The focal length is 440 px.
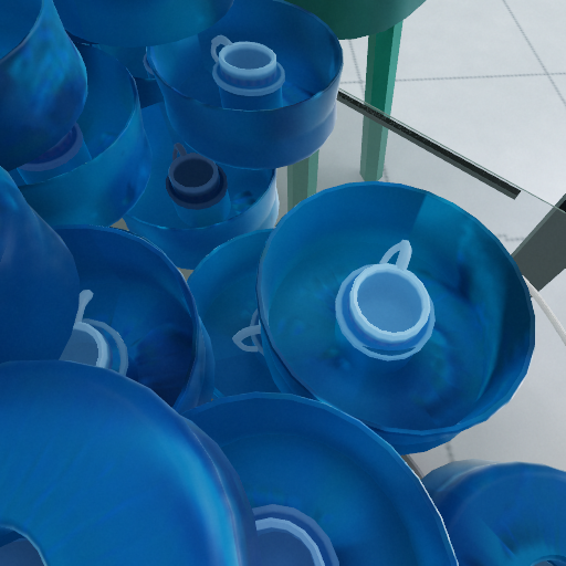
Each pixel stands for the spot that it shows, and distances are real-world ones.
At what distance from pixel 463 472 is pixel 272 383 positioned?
55mm

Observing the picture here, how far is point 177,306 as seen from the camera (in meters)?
0.111

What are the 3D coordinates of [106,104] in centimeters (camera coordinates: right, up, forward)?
(-5.6, 5.6, 13.9)

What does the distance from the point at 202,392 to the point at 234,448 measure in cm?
1.4

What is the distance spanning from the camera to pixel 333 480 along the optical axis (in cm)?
9.3

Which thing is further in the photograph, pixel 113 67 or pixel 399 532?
pixel 113 67

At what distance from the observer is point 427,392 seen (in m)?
0.103

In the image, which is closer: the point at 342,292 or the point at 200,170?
the point at 342,292

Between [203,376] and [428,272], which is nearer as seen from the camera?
[203,376]

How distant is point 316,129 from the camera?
0.131 metres

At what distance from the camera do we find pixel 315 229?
0.363 feet

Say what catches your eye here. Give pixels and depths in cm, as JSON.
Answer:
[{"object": "blue cap", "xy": [370, 285], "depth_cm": 10.4}]

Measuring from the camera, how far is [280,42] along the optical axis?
0.153m

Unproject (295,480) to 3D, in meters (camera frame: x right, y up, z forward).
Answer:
(0.003, -0.041, 0.093)

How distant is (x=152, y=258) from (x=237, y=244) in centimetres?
3.5

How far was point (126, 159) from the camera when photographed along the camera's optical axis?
0.115 metres

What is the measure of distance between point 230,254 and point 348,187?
0.137 ft

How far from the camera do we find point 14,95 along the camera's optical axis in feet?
0.294
